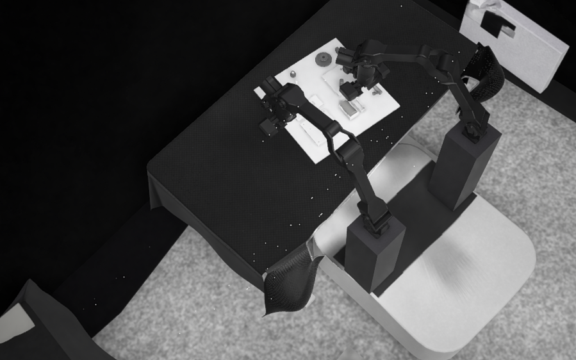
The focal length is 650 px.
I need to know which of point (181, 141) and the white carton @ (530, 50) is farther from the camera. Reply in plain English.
The white carton @ (530, 50) is farther.

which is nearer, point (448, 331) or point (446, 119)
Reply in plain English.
Point (448, 331) is nearer.

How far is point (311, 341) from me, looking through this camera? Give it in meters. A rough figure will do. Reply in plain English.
I'd estimate 2.8 m.

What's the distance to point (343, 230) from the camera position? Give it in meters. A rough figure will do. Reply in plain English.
Maybe 2.7 m.

